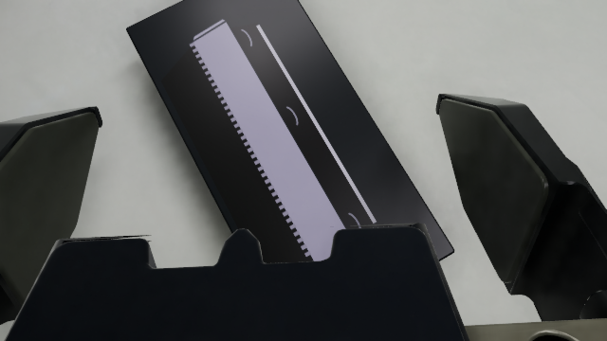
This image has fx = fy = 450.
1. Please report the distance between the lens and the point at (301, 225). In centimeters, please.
That's 12.9 cm.
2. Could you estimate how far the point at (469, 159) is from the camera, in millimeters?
The point at (469, 159) sits about 103 mm away.
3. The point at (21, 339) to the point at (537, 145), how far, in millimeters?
About 80 mm apart.
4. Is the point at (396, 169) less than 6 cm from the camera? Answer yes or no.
no
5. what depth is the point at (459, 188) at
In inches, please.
4.3 in from the camera.
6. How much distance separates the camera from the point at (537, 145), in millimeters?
That's 80 mm.
